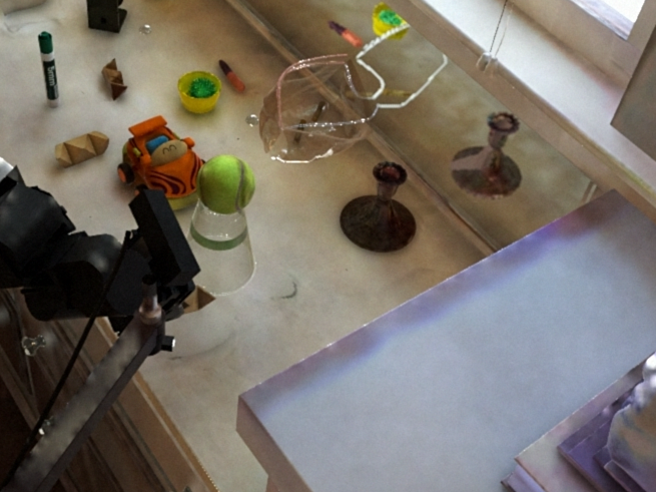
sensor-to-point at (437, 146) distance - 48.0 inches
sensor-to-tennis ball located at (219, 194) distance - 39.9 inches
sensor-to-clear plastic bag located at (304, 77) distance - 50.8 inches
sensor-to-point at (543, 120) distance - 40.8 inches
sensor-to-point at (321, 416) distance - 31.0 inches
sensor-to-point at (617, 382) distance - 31.2 inches
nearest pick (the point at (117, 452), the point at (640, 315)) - the point at (640, 315)
